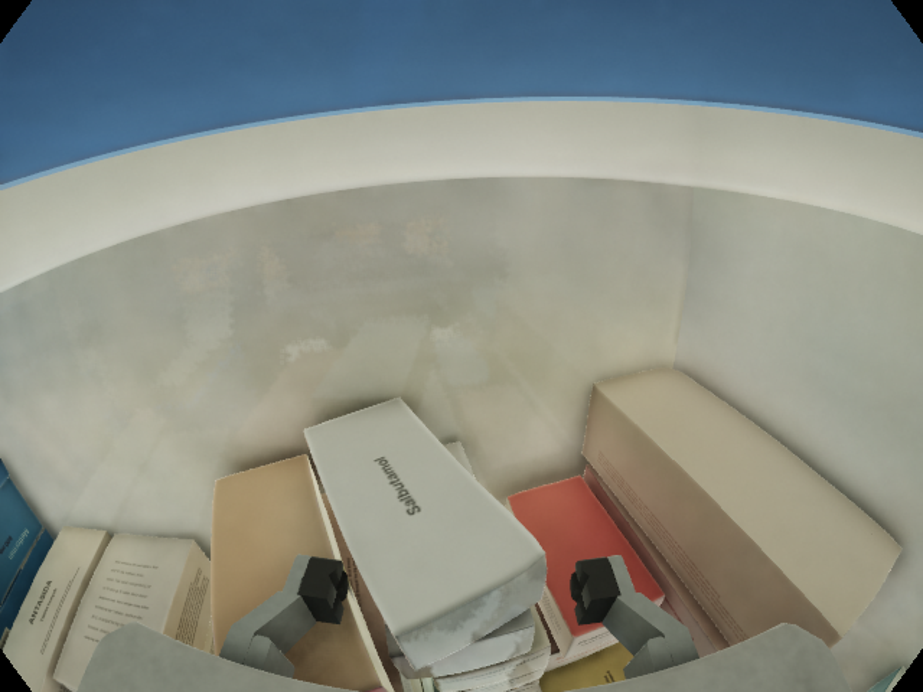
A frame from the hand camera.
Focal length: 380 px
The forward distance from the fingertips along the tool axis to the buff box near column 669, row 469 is 2.2 inches.
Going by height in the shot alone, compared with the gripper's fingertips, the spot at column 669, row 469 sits higher.
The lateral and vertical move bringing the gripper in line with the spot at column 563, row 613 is 2.0 inches to the right and 2.9 inches down.
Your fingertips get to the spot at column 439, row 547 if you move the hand 0.3 inches to the left, 0.1 inches up and 0.3 inches forward.
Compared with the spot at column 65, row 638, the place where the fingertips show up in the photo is higher.
